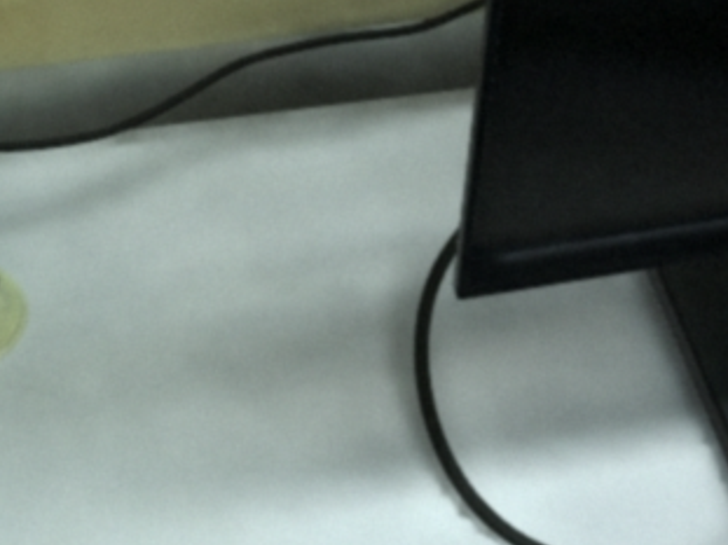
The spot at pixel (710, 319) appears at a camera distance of 34.7 inches.
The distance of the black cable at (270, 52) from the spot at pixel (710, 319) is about 10.0 inches.
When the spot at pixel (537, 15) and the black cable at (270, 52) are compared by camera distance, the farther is the black cable at (270, 52).
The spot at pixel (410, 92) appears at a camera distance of 40.8 inches.
